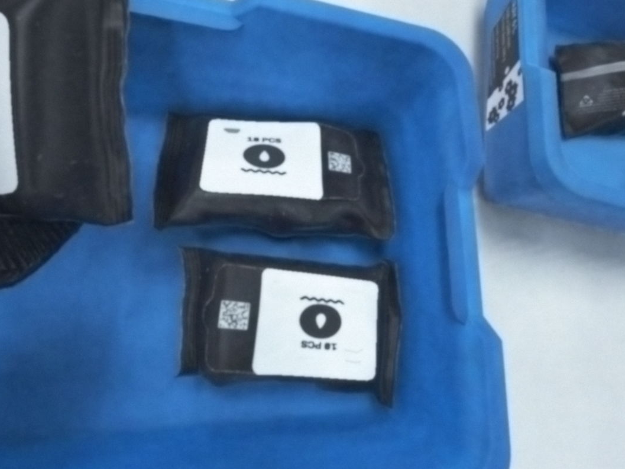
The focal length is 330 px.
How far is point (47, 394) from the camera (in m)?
0.172
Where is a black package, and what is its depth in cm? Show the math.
Location: (604, 101)
Edge pixels: (617, 40), (624, 136)
Apparent size = sqrt((624 - 617)^2 + (136 - 40)^2) = 96 px
Actual size ≈ 8.1 cm
Depth = focal length * actual size / apparent size = 330 * 8.1 / 96 = 27.8 cm
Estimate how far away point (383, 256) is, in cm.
22.4
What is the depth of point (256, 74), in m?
0.184
